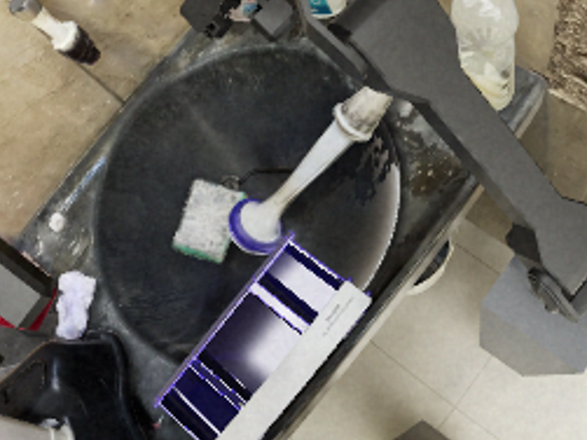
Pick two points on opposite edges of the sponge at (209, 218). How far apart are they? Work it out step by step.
True size ≈ 12.2 cm
Opposite edges: (197, 257), (221, 184)
Size in the image = √((221 - 197)² + (257 - 184)²) = 77 px
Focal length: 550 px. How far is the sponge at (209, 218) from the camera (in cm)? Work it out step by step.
Depth = focal length × true size / size in the image = 550 × 12.2 / 77 = 87.1 cm
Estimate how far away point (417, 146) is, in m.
0.672
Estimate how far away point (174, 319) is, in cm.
72.5
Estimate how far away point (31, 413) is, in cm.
53.9
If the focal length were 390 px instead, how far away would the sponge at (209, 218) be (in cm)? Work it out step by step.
Depth = focal length × true size / size in the image = 390 × 12.2 / 77 = 61.8 cm
